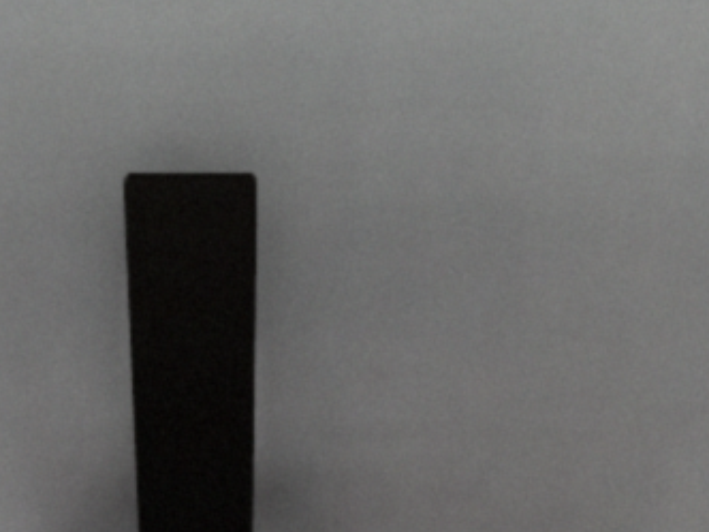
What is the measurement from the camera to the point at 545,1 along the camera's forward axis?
0.117 meters

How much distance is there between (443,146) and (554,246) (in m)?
0.015

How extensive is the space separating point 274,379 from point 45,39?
0.133 ft

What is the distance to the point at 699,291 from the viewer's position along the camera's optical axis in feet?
0.437

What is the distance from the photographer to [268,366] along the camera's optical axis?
0.134 m

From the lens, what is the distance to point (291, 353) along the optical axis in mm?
133

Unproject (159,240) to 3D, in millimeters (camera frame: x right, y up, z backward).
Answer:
(-13, 2, -87)

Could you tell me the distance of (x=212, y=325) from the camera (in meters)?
0.091

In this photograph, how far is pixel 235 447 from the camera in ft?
0.315

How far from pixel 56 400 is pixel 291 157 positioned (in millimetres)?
35

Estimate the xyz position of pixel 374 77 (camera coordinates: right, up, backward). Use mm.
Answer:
(2, 16, -119)

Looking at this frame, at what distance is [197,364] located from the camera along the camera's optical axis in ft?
0.302

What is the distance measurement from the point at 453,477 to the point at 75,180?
0.050 meters

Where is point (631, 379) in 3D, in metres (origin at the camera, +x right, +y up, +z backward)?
(0.027, -0.011, -0.138)

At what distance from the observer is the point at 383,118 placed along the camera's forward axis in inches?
4.78

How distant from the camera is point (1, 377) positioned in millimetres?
132
